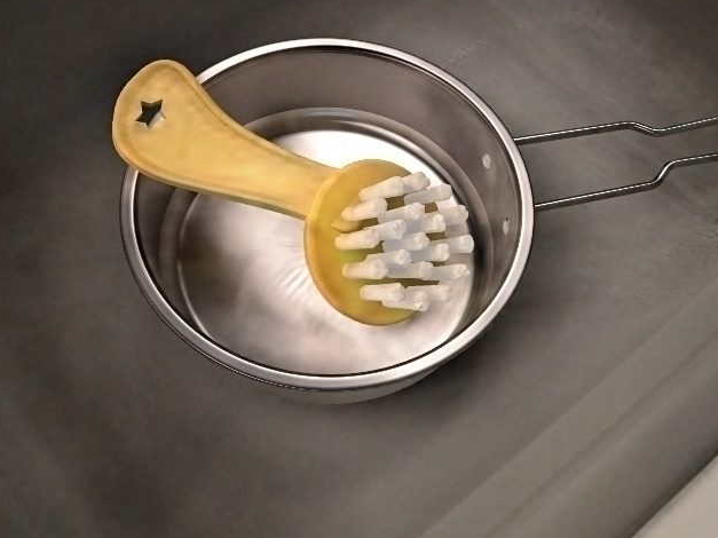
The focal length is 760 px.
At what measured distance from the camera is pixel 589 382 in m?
0.183

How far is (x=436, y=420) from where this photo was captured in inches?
7.40

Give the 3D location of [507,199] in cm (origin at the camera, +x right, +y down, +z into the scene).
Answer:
(3.7, -1.7, 19.2)

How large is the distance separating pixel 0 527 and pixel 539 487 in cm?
11.4

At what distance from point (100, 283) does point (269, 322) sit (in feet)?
0.151

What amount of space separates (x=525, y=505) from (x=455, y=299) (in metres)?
0.094

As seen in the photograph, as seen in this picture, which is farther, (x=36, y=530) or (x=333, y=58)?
(x=333, y=58)

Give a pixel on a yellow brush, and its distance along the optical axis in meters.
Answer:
(396, 262), 0.175 meters

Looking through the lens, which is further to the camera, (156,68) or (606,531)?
(156,68)

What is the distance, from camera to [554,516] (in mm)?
109

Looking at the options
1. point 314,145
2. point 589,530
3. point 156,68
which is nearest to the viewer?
point 589,530

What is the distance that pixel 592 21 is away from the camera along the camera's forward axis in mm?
243

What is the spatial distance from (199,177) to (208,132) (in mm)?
13

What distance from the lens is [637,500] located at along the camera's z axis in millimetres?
111

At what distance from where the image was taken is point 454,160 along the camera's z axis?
216mm

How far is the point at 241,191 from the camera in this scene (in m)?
0.182

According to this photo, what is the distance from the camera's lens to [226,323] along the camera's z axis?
0.196 m

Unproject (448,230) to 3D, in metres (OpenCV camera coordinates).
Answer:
(0.025, -0.011, 0.212)
